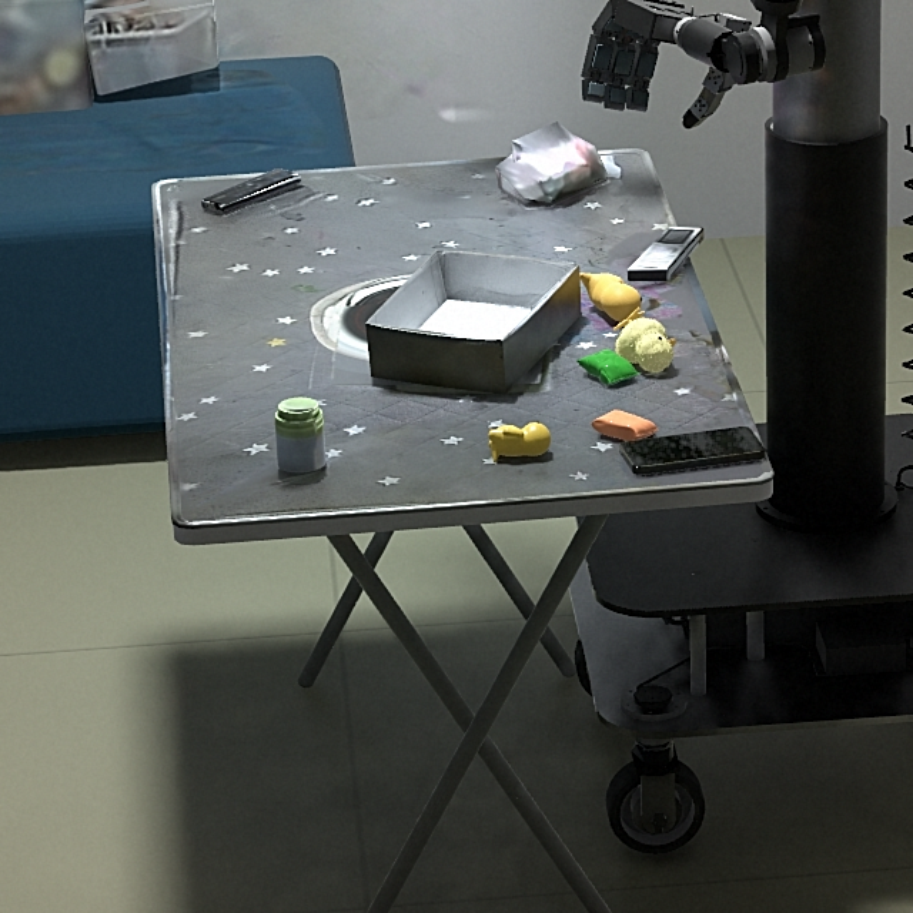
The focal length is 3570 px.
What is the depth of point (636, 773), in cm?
463.3
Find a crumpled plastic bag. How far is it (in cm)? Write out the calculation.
Location: (562, 154)
Opposite edges: (531, 132), (562, 200)
Apparent size = √((562 - 531)² + (200 - 132)²) = 75 px
True size ≈ 10.7 cm
Distance = focal length × true size / apparent size = 3570 × 10.7 / 75 = 509.3 cm
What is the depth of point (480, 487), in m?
4.043
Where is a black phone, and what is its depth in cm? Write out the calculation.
Location: (748, 445)
Opposite edges: (623, 459), (760, 442)
Apparent size = √((760 - 623)² + (459 - 442)²) = 138 px
True size ≈ 16.0 cm
Distance = focal length × true size / apparent size = 3570 × 16.0 / 138 = 413.9 cm
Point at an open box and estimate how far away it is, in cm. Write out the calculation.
Location: (448, 318)
Opposite edges: (376, 311), (566, 330)
Apparent size = √((566 - 376)² + (330 - 311)²) = 191 px
True size ≈ 24.5 cm
Distance = focal length × true size / apparent size = 3570 × 24.5 / 191 = 457.9 cm
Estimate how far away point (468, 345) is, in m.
4.267
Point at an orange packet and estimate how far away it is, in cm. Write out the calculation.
Location: (612, 425)
Opposite edges: (596, 418), (653, 433)
Apparent size = √((653 - 596)² + (433 - 418)²) = 59 px
True size ≈ 6.8 cm
Distance = focal length × true size / apparent size = 3570 × 6.8 / 59 = 411.5 cm
